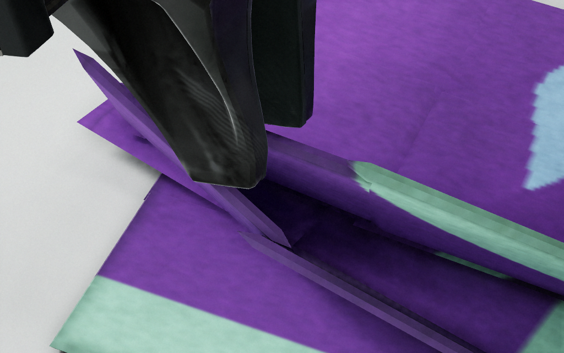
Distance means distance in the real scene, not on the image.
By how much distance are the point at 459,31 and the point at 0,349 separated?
0.201 meters

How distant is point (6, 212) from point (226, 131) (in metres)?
0.122

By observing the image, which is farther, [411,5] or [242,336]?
[411,5]

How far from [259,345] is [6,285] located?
80mm

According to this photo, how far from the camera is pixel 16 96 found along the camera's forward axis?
0.466 meters

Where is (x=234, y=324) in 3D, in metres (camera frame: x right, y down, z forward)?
(-0.014, 0.043, 0.395)

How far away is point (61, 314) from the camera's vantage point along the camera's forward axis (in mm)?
401

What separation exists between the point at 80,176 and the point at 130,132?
24mm

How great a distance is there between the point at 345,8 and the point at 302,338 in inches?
5.83

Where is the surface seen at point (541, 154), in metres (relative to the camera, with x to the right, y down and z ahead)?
(0.085, -0.007, 0.442)

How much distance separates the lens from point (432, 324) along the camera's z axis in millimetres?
386

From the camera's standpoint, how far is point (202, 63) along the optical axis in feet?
1.025

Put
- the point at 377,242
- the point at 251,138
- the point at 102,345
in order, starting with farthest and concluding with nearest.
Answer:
the point at 377,242, the point at 102,345, the point at 251,138

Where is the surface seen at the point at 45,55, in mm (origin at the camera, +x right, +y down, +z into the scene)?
(-84, -43, 482)

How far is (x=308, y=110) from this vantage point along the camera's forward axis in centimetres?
36.0

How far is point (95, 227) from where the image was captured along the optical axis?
0.426 m

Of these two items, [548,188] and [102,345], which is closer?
[102,345]

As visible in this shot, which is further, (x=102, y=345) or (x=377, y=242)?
(x=377, y=242)

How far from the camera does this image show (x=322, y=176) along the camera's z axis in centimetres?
37.7

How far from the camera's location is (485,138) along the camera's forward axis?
44.6 cm

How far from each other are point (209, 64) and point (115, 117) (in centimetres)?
13.5

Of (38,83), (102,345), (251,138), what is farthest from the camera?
(38,83)

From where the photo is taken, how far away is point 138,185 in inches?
17.30
